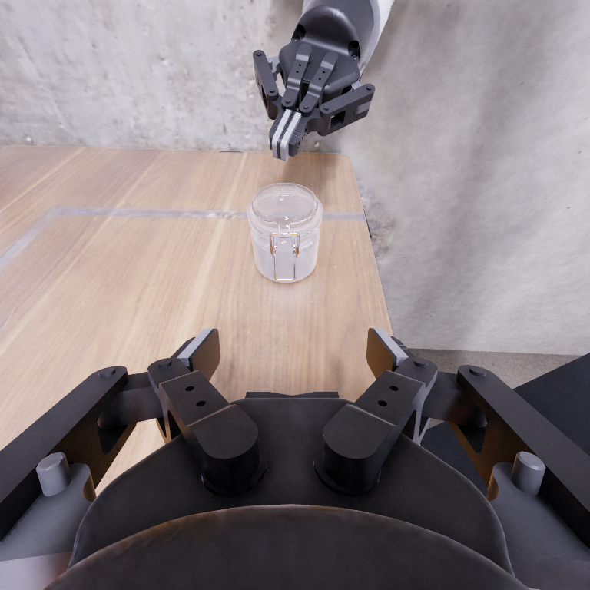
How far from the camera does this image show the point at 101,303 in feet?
0.942

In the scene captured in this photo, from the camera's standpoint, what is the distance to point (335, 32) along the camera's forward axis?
239 mm

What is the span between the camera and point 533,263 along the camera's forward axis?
754 mm

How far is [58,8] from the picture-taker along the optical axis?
0.388 m

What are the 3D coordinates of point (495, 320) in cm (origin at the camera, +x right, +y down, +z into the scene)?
(79.0, 10.1, 99.7)

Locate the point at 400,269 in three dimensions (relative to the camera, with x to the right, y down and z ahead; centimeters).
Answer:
(33.2, -8.1, 79.6)

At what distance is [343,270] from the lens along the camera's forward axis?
0.323 meters

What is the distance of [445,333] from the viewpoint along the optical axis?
108.9cm

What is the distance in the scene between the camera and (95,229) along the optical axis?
0.368 meters

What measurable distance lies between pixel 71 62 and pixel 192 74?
0.682 ft

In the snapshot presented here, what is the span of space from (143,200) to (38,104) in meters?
0.332

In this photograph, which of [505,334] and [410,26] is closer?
[410,26]

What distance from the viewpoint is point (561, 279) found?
31.59 inches

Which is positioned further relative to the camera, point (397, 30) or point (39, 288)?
point (397, 30)

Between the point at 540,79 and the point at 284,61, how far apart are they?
48.6 centimetres

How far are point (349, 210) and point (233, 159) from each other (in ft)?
0.890

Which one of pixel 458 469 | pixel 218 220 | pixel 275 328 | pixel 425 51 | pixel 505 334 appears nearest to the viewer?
pixel 275 328
